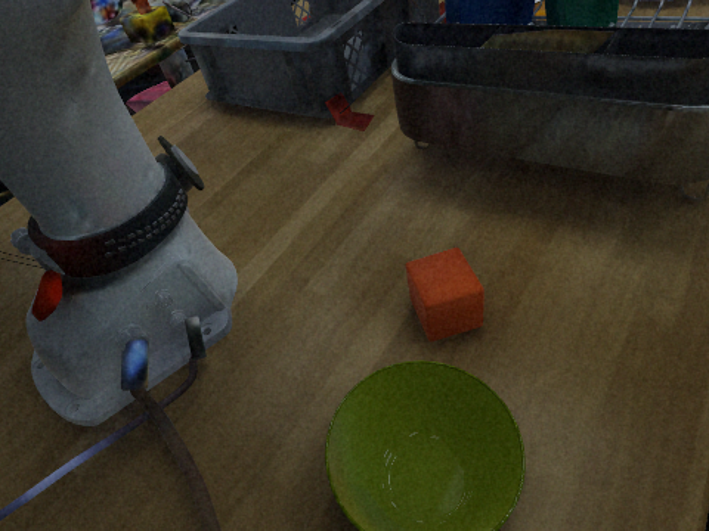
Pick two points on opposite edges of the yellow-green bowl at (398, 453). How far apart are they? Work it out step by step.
Actual size ~ 12.1 cm
Edges: (325, 445), (524, 445)
Apparent size = 524 - 325 = 199 px
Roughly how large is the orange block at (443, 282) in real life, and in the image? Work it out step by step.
Actual size ~ 7.0 cm
Edges: (434, 253), (459, 333)
Apparent size = sqrt((459 - 434)**2 + (333 - 253)**2) = 84 px
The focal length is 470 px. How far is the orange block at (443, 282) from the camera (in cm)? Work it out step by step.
Distance = focal length * actual size / apparent size = 470 * 7.0 / 84 = 39.2 cm
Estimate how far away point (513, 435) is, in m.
0.29
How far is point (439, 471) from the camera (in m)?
0.33
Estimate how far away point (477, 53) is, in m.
0.42
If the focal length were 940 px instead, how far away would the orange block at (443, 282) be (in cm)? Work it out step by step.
Distance = focal length * actual size / apparent size = 940 * 7.0 / 84 = 78.3 cm
